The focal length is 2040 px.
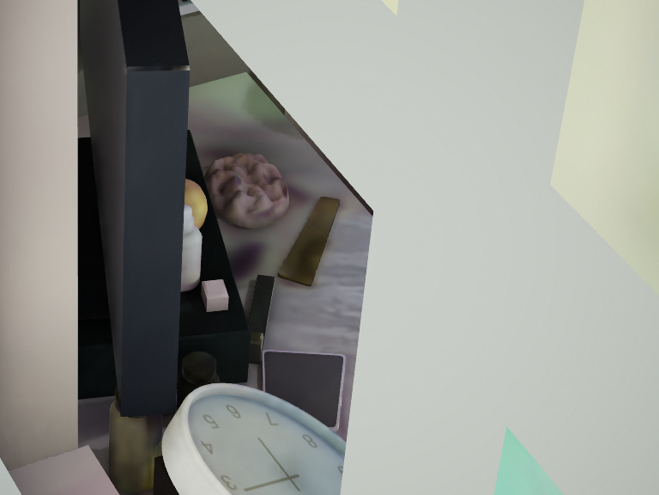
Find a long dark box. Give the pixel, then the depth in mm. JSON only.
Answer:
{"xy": [255, 328], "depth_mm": 2710}

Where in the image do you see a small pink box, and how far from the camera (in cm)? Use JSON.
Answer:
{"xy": [215, 301], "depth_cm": 260.9}

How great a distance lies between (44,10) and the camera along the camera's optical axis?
196.9cm

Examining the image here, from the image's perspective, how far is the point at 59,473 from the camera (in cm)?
233.2

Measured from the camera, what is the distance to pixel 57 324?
7.332ft

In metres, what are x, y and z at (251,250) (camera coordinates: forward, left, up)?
(2.857, 0.109, -0.004)

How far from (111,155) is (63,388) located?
271 mm

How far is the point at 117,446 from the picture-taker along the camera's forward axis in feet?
8.008

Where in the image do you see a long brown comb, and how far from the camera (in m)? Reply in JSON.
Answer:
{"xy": [305, 245], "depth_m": 2.868}

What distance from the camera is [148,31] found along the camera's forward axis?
83.16 inches

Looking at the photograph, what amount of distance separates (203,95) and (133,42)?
1038 millimetres

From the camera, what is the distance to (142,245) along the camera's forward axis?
220.8 centimetres

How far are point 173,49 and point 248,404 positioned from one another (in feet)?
1.796

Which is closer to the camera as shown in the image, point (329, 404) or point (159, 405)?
point (159, 405)

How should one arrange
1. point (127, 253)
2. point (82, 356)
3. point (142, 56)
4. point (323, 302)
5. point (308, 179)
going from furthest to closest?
point (308, 179)
point (323, 302)
point (82, 356)
point (127, 253)
point (142, 56)

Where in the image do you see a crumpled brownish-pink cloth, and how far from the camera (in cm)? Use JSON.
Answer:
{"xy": [255, 181], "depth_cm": 294.2}

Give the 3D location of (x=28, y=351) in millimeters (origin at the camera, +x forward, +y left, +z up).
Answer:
(2238, 330, -114)

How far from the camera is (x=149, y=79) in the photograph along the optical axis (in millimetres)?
2070

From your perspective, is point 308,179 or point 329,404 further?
point 308,179

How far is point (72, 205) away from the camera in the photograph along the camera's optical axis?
2.140 m

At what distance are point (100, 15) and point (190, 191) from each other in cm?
32.6
